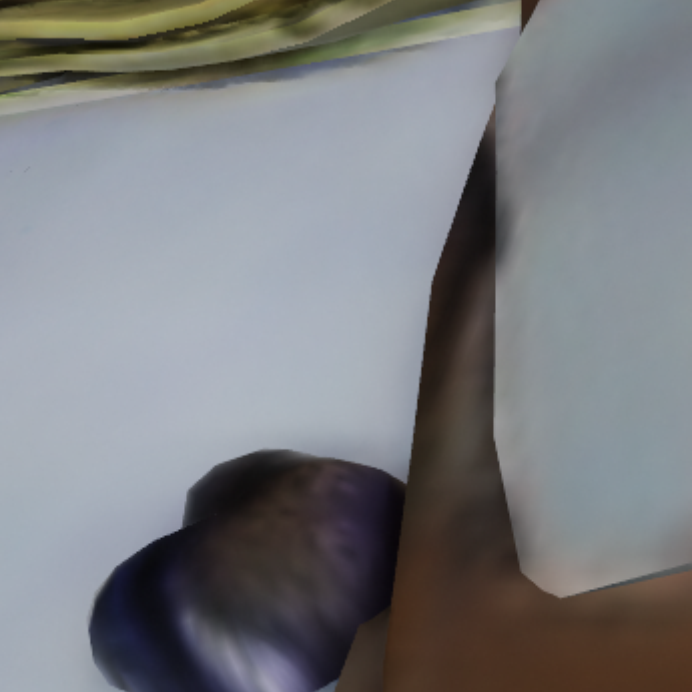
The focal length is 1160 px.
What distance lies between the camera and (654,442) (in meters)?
0.20

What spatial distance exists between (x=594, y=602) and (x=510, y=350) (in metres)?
0.06

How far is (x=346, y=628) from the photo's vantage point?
0.714 ft

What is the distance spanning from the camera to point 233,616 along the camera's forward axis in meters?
0.21

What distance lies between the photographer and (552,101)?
0.29 m

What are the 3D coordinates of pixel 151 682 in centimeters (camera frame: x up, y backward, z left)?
(-6.6, -23.3, 3.8)

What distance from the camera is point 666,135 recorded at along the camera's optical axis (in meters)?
0.26

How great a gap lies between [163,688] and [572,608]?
88 millimetres

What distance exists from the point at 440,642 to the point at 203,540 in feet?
0.17

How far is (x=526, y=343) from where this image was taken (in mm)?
235

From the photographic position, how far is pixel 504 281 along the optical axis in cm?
24.9

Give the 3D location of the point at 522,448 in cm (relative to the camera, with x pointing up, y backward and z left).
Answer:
(-1.9, -21.7, -3.3)

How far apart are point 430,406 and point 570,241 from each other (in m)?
0.05

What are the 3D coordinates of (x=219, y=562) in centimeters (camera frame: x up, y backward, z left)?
(-4.0, -21.7, 2.3)

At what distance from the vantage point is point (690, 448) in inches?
7.90

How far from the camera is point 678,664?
17.3 cm

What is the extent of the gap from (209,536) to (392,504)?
3.6 centimetres
